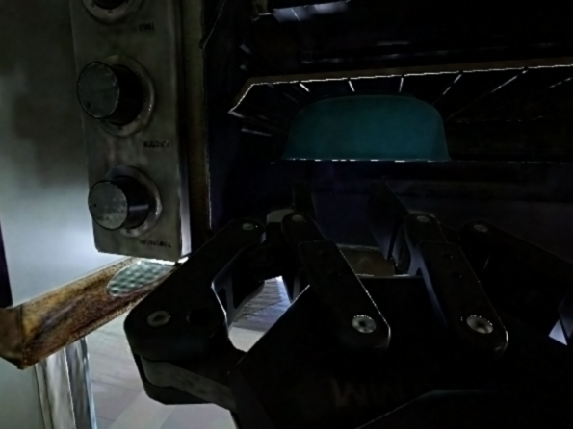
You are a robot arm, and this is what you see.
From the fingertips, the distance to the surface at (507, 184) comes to 0.333 m.
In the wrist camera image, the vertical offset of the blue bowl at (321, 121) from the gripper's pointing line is 0.027 m up.
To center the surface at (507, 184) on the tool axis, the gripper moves 0.245 m to the right and 0.081 m down.
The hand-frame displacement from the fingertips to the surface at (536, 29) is 0.218 m to the right, 0.076 m up and 0.211 m forward.
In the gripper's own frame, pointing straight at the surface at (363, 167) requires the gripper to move down.
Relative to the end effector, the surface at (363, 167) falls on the right.
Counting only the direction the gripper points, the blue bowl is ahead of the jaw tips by 0.053 m.
